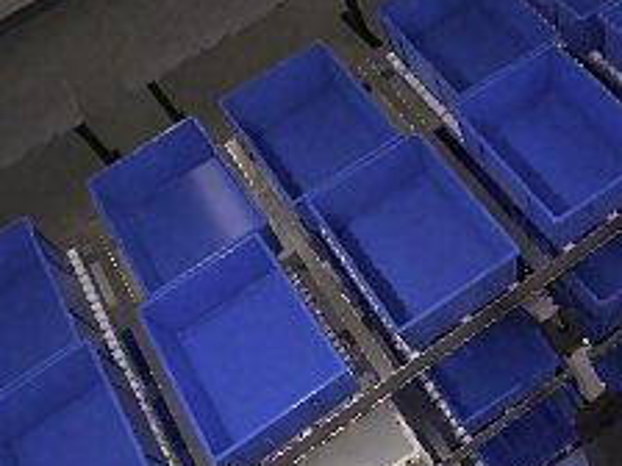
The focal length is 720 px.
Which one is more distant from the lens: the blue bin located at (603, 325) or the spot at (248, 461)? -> The blue bin located at (603, 325).
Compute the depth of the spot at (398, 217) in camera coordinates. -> 2.06 m.
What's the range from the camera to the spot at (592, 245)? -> 1.86 m.
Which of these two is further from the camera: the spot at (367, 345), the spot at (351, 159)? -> The spot at (351, 159).
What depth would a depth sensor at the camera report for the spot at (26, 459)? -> 2.06 m.
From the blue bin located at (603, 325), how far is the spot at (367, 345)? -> 0.79 m.
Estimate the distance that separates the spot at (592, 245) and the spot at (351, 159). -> 0.78 m.
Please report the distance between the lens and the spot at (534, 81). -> 2.05 m.
